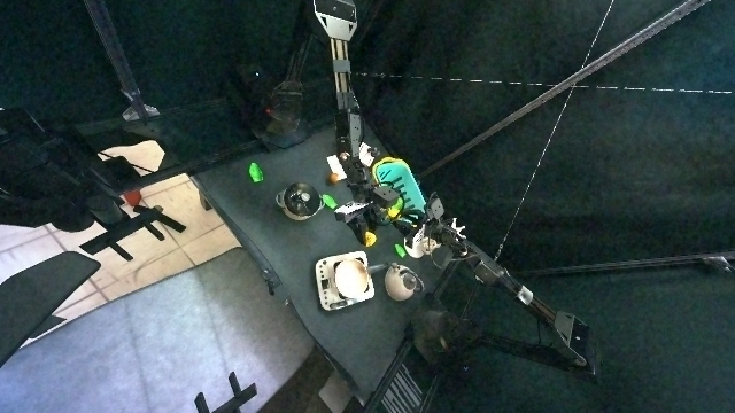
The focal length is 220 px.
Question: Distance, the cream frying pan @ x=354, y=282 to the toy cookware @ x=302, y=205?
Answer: Around 294 mm

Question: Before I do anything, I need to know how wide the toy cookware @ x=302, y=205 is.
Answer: Around 110 mm

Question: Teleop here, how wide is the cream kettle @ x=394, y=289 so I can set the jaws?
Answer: Around 121 mm

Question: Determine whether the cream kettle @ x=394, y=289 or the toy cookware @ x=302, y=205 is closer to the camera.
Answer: The toy cookware

